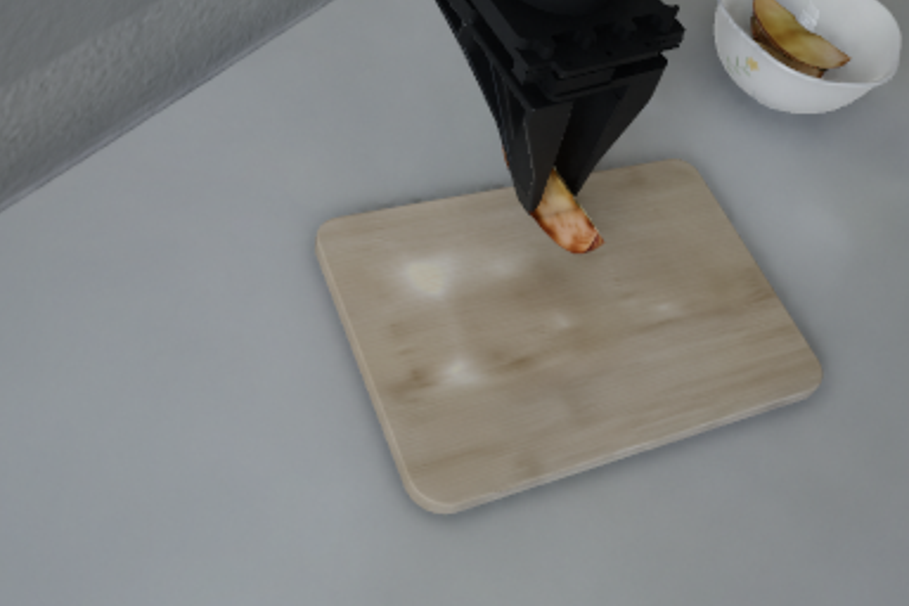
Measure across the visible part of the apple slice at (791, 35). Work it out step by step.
Real size ~ 6.3 cm
Edges: (752, 5), (834, 68)
Apparent size = sqrt((834 - 752)**2 + (68 - 5)**2) = 103 px
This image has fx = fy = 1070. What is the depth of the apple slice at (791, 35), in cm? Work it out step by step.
Depth = focal length * real size / apparent size = 1070 * 6.3 / 103 = 65.4 cm
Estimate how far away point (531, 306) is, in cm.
50.8
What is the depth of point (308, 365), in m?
0.467
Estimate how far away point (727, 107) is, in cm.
65.7
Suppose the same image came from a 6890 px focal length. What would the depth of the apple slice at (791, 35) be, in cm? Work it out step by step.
Depth = focal length * real size / apparent size = 6890 * 6.3 / 103 = 421.4 cm
